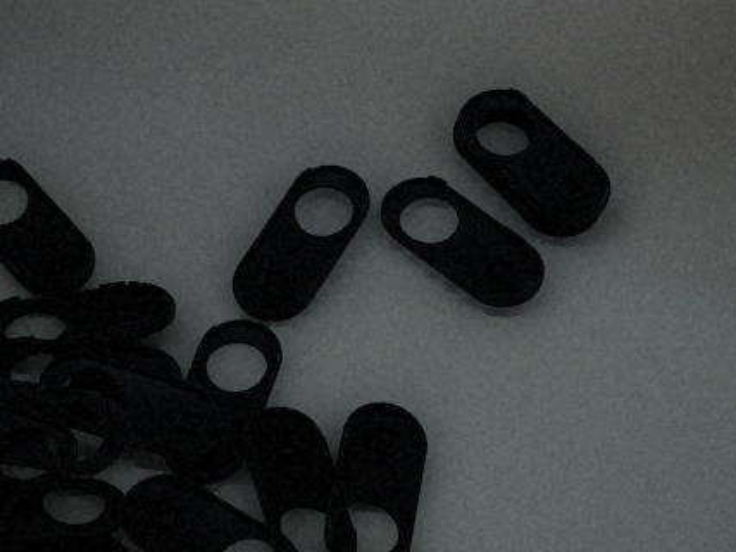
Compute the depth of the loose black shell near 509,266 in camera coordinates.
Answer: 565 mm
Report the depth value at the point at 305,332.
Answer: 562 mm
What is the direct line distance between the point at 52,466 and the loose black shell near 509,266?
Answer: 86 mm
